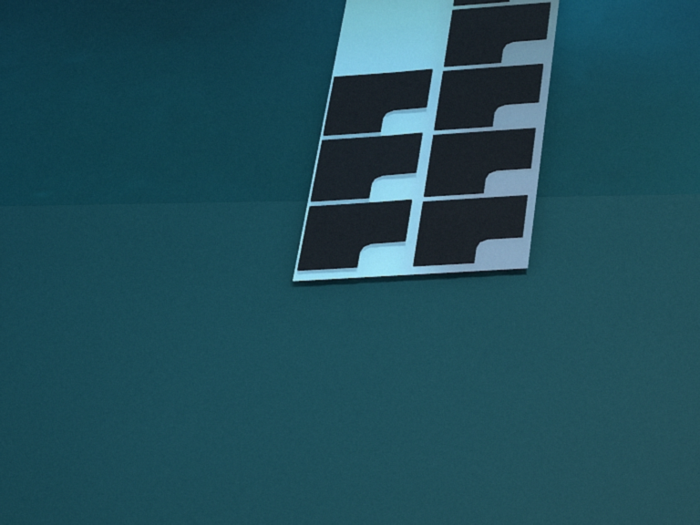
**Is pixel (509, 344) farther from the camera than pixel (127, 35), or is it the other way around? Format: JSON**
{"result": "pixel (127, 35)"}

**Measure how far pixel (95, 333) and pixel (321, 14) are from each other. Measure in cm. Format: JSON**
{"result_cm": 12}

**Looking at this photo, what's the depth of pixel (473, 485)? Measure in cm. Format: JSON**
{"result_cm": 66}

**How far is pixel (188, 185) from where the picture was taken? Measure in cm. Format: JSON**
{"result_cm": 76}

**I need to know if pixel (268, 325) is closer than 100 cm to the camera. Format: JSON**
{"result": true}

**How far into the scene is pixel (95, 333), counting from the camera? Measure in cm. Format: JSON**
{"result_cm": 73}

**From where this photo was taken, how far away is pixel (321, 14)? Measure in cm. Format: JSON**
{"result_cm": 79}

